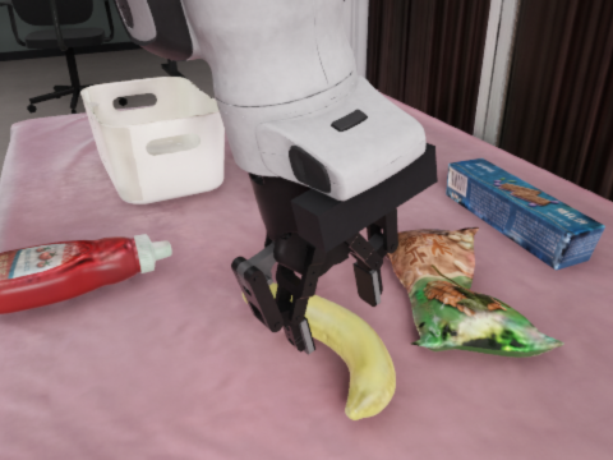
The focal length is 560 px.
Distance of point (530, 449) from the lens?
a. 0.569 m
b. 0.252 m
c. 0.168 m
d. 0.379 m
d
I want to know how far the yellow banana @ (356, 348) is from the blue cookie box @ (552, 230).
a. 0.273 m
b. 0.068 m
c. 0.172 m
d. 0.108 m
a
Is the blue cookie box @ (552, 230) less than 0.3 m away from where the picture was taken?
a. Yes
b. No
b
What depth would a depth sensor at the camera report for point (171, 182)?
a. 1.513 m
b. 0.726 m
c. 0.349 m
b
Can you tell how far the yellow banana @ (356, 348) is from the camera?
a. 4.386 m
b. 2.015 m
c. 0.425 m
d. 0.926 m
c
how far away is point (488, 290) from the camera in this shot
a. 0.914 m
b. 0.326 m
c. 1.530 m
d. 0.546 m
d
